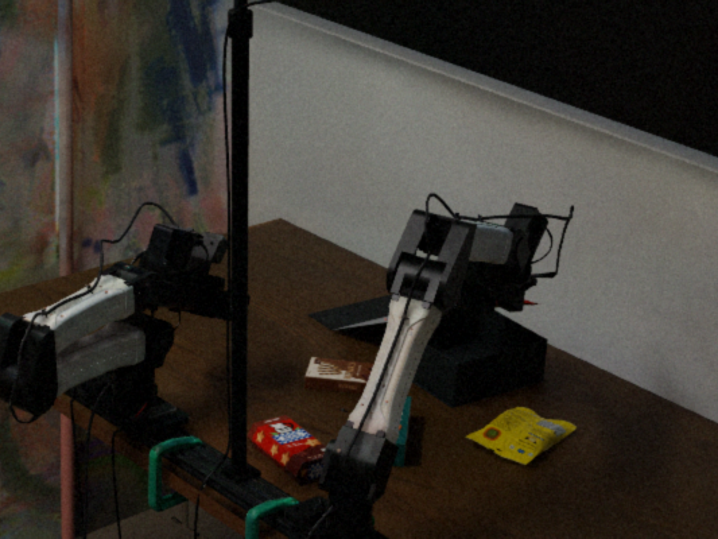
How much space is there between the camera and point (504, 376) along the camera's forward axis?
2983mm

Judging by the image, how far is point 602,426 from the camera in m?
2.906

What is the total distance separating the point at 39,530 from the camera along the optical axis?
3838 mm

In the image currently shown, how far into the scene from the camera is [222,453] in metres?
2.752

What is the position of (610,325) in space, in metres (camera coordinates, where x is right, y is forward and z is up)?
(0.443, 3.164, -0.098)

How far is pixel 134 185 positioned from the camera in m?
3.691

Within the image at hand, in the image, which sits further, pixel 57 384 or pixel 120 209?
pixel 120 209

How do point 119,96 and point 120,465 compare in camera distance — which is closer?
point 119,96

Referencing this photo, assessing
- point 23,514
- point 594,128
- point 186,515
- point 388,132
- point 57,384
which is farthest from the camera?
point 23,514

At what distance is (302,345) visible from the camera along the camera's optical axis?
3.124m

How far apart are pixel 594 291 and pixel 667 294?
16.5 centimetres

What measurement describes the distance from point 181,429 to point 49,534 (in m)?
1.193

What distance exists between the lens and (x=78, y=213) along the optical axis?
361.5 cm

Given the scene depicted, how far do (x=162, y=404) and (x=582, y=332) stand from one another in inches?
33.13

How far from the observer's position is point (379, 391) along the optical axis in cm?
244.3

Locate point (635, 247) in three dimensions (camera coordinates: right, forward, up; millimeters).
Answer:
(473, 3082, 38)

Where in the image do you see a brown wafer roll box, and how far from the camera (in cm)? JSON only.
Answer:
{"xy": [329, 377], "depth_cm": 296.0}

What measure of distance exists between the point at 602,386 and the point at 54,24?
1.257 m

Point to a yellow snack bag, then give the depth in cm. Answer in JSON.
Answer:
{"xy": [505, 434], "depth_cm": 281.2}
